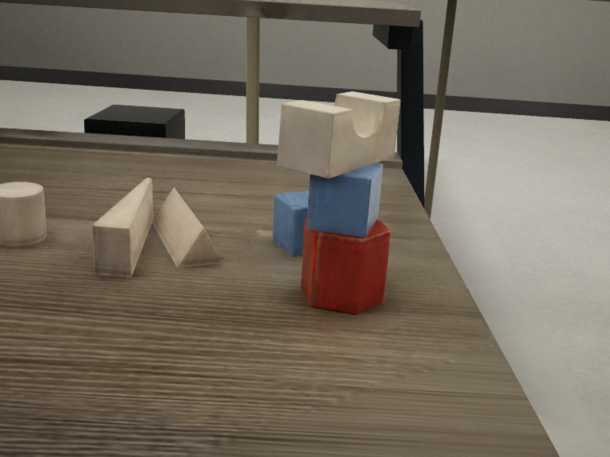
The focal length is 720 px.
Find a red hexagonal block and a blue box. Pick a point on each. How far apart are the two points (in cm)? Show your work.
Red hexagonal block: at (330, 285), depth ~ 34.7 cm
Blue box: at (352, 209), depth ~ 33.4 cm
Offset in the image plane ~ 3.7 cm
Depth offset = 34.7 - 33.4 = 1.3 cm
Straight-line distance = sqrt(offset in the image plane**2 + depth offset**2) = sqrt(3.7**2 + 1.3**2) = 3.9 cm
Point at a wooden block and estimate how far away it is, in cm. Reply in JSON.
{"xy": [345, 137], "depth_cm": 32.5}
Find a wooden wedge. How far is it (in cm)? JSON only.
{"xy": [119, 232], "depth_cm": 36.6}
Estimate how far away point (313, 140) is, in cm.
32.2
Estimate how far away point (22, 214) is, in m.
0.401
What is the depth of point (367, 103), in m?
0.354
